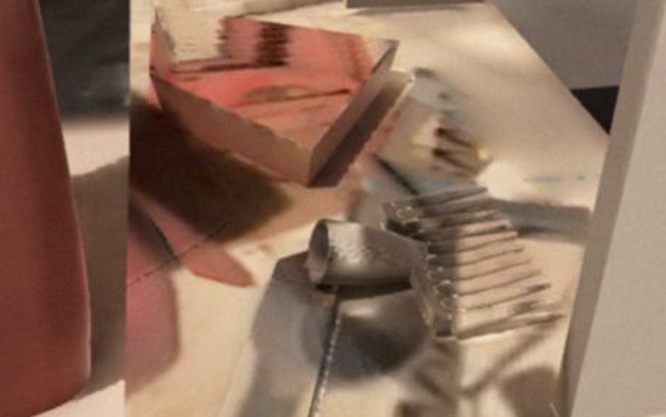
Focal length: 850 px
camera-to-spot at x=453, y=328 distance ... 14.4 in
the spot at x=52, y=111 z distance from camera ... 13.5 in
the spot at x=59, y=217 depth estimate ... 14.3 in
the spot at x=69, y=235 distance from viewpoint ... 14.7 in
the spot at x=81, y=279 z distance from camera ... 15.4 in
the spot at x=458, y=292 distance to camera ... 15.0 in
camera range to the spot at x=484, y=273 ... 15.5 in
